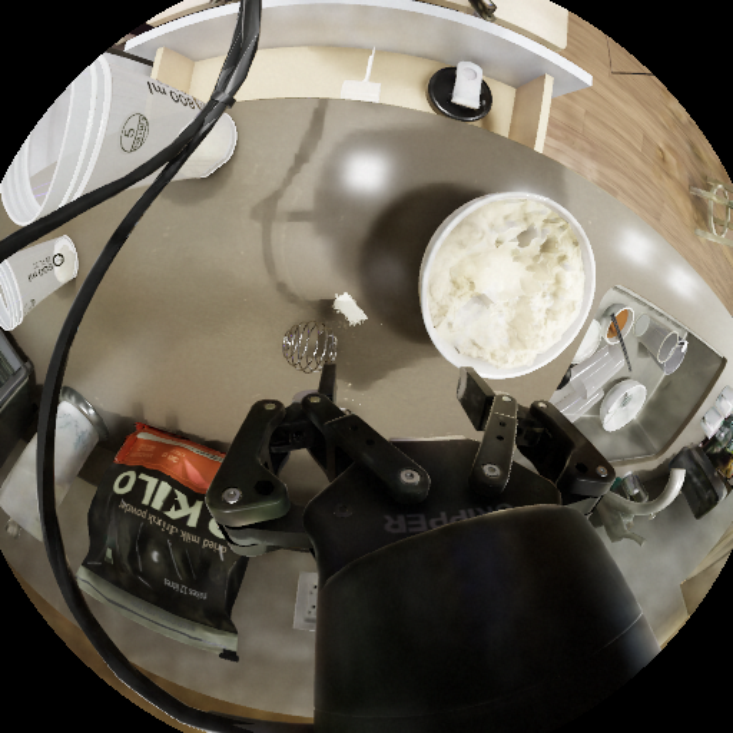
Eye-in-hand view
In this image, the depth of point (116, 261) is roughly 9 inches.
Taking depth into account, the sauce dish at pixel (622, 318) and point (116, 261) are 36 inches apart.
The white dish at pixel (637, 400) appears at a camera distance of 22 inches.
